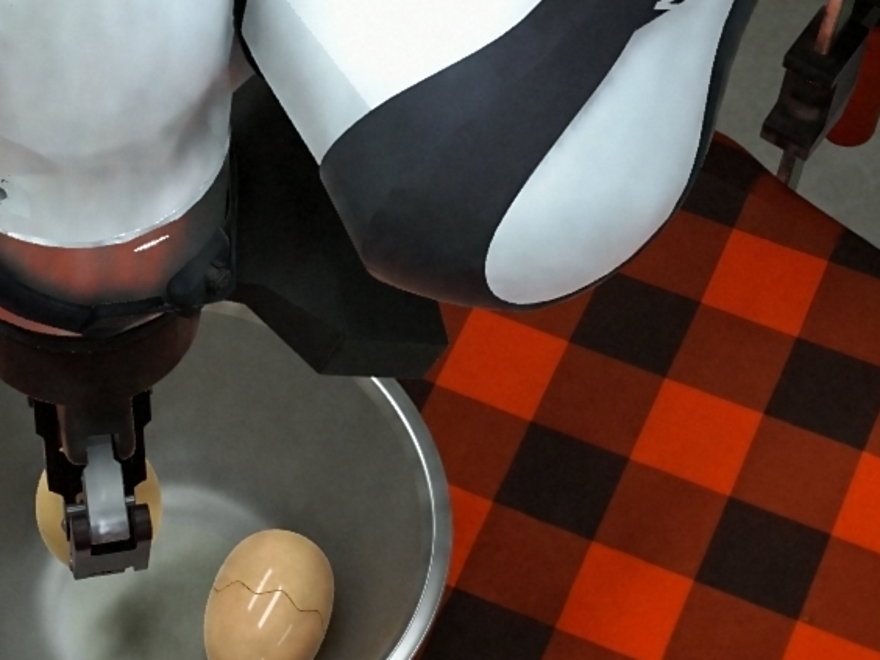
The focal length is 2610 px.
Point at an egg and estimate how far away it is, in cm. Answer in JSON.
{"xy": [248, 612], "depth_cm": 91.8}
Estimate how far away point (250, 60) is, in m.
0.700
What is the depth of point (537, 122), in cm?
61.5
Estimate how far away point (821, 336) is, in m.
1.035
